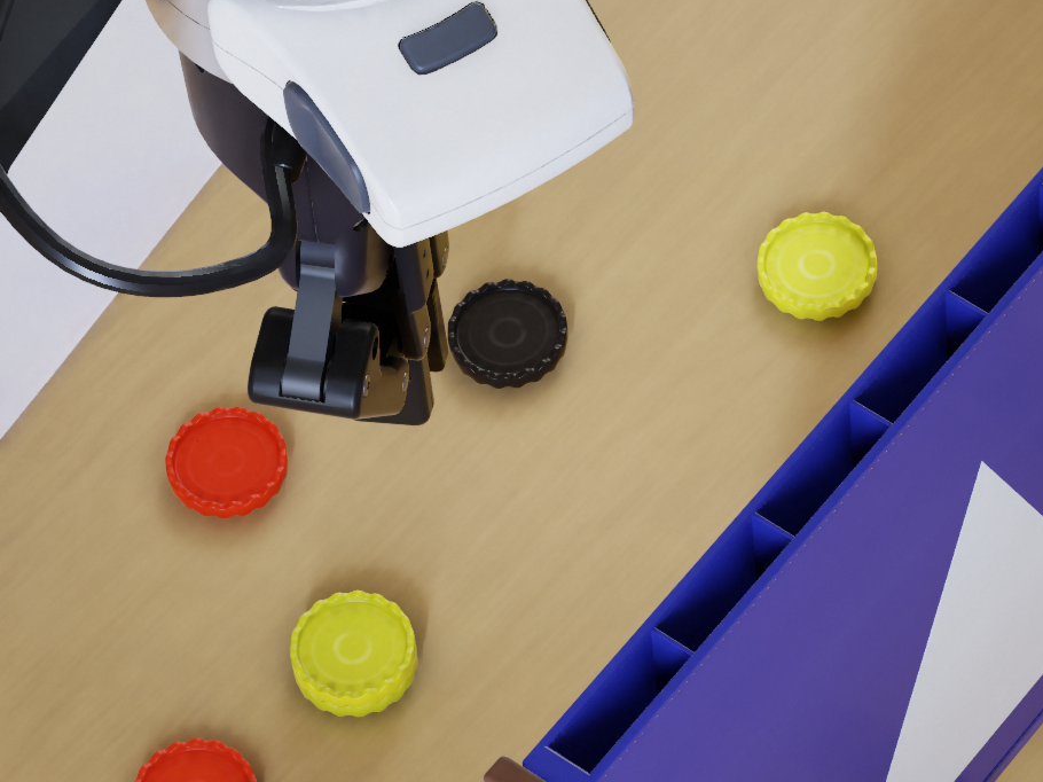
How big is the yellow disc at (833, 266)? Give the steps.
Physical size: about 3.2 cm
Edges: (757, 266), (876, 266)
Size in the image = 876 - 757 = 119 px
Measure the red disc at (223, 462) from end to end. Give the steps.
Physical size: about 3.2 cm
Edges: (166, 472), (287, 451)
Size in the image = sqrt((287 - 166)^2 + (472 - 451)^2) = 123 px
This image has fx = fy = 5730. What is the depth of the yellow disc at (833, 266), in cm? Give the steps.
Distance from the camera = focal length * physical size / size in the image = 5730 * 3.2 / 119 = 154.1 cm
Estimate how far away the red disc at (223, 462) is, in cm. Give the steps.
Distance from the camera = focal length * physical size / size in the image = 5730 * 3.2 / 123 = 149.1 cm
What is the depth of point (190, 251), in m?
1.551
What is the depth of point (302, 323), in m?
1.351
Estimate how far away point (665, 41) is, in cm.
158.4
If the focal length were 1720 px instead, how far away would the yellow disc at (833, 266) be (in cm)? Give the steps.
Distance from the camera = focal length * physical size / size in the image = 1720 * 3.2 / 119 = 46.3 cm
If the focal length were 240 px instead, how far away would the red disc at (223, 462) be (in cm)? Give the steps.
Distance from the camera = focal length * physical size / size in the image = 240 * 3.2 / 123 = 6.2 cm
